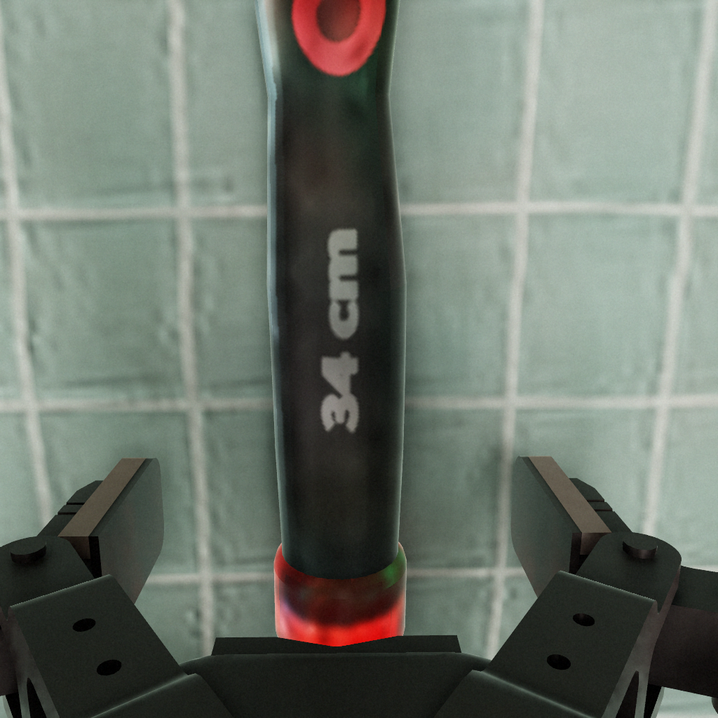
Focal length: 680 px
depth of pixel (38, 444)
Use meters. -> About 0.169 meters
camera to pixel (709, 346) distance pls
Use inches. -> About 6.6 inches
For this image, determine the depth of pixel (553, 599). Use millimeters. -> About 84 millimeters
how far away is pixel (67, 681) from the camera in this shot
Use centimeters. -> About 7.0 centimeters
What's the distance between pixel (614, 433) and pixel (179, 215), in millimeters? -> About 119 millimeters
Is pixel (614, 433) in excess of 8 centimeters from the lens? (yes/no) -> Yes
